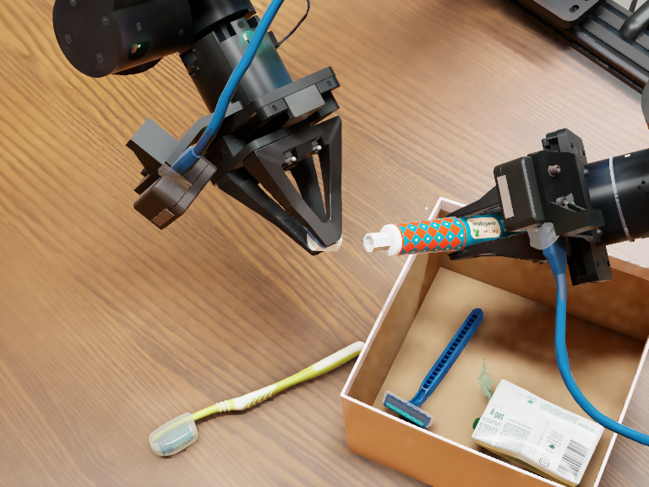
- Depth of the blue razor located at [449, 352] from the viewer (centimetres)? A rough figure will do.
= 89
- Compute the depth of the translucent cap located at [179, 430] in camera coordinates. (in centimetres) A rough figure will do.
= 86
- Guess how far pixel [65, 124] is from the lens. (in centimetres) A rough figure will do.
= 106
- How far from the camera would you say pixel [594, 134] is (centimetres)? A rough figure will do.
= 101
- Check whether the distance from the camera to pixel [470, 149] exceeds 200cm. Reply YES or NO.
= NO
